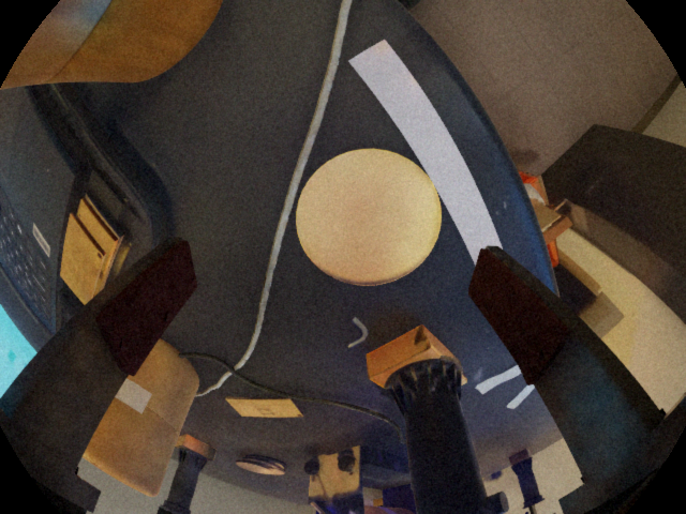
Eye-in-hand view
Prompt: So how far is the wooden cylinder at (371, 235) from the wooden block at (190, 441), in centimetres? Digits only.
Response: 40.7

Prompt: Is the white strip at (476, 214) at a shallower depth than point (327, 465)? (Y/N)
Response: Y

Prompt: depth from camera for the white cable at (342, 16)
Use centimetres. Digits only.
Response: 7.8

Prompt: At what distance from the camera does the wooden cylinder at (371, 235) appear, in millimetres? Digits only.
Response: 129

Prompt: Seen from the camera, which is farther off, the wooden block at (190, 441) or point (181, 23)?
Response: wooden block at (190, 441)

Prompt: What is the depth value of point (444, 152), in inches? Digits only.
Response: 4.3

